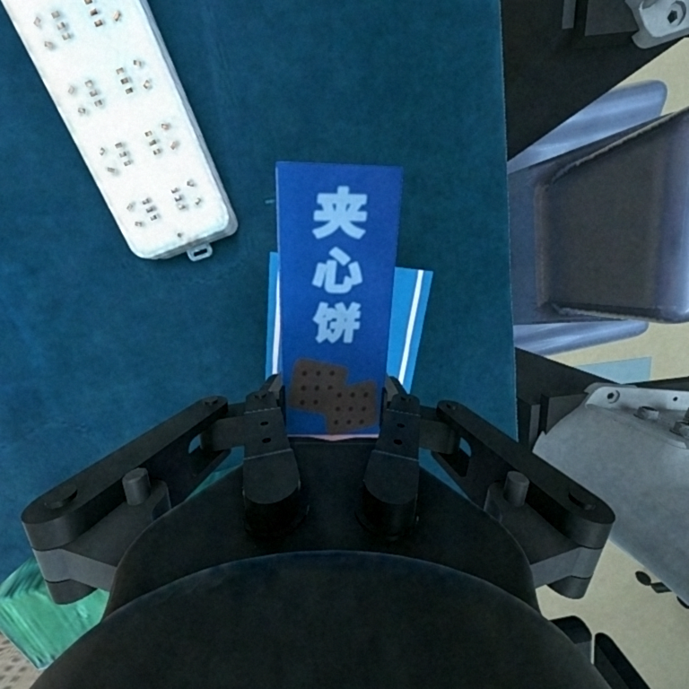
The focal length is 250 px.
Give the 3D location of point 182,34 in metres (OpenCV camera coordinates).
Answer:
(-0.134, -0.256, 0.208)

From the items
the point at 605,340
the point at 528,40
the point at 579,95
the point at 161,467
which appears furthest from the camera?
the point at 605,340

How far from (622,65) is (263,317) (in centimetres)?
46.7

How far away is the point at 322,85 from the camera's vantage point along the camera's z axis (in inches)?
8.66

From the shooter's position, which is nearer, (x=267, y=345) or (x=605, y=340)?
(x=267, y=345)

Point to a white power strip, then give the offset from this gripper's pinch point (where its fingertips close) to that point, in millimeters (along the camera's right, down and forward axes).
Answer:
(113, 71), offset (-167, -229, 37)

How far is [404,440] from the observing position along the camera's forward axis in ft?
0.245

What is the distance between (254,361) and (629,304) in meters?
0.436

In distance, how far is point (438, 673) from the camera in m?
0.018

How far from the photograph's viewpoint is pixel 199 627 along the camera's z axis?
0.066 feet

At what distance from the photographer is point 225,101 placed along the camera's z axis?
0.220 m

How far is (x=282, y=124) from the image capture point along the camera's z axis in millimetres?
225

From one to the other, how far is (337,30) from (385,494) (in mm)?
335

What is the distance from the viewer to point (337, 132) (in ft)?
0.750

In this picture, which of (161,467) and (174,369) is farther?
(174,369)

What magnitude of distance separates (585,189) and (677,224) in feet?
0.350

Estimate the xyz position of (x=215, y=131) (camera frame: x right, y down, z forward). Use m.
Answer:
(-0.115, -0.190, 0.225)

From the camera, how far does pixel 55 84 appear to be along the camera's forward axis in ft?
0.622
